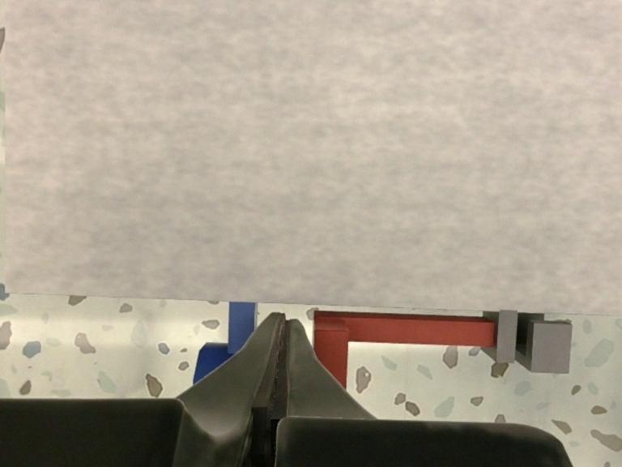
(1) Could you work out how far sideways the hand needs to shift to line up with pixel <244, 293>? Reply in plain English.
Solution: For the fingers to line up with pixel <244, 293>, the hand should shift 0.5 inches to the left.
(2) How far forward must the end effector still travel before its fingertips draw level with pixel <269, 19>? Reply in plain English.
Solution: The along-axis distance from the fingertips to pixel <269, 19> works out to 2.4 inches.
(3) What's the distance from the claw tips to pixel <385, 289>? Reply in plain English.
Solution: Pixel <385, 289> sits 1.2 inches from the gripper's fingertips.
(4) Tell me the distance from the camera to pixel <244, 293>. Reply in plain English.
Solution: The depth of pixel <244, 293> is 5.7 inches.
